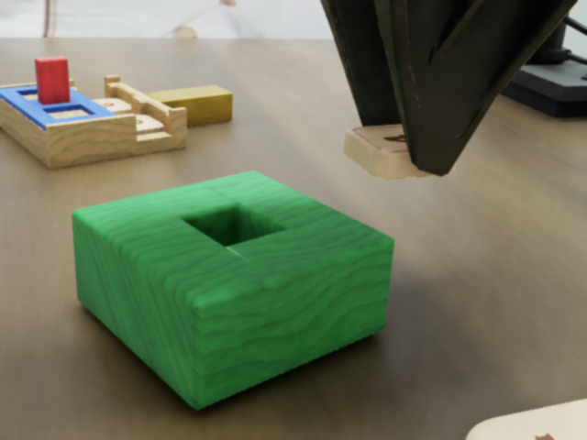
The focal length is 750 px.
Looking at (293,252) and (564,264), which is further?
(564,264)

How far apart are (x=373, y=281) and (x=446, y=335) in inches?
1.46

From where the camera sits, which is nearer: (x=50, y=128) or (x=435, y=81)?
(x=435, y=81)

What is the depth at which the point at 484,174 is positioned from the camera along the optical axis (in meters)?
0.408

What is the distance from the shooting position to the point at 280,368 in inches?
8.70

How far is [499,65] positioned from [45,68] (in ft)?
0.901

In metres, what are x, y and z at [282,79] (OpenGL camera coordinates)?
(-0.008, 0.112, -0.593)

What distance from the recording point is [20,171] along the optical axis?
1.226ft

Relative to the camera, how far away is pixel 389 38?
0.188 metres

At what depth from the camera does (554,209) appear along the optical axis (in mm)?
366

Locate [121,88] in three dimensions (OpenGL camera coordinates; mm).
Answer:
(-107, 82, -466)

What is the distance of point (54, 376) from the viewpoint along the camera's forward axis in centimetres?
22.1

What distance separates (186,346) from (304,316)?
0.038 metres

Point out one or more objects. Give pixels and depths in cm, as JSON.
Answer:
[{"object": "wooden box", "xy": [60, 133], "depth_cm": 37.4}, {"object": "beige block", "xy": [391, 162], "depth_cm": 21.2}]

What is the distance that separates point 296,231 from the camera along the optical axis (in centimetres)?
23.7

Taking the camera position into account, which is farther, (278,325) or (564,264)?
(564,264)

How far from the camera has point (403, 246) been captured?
31.7 cm

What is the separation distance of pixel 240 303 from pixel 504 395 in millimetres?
86
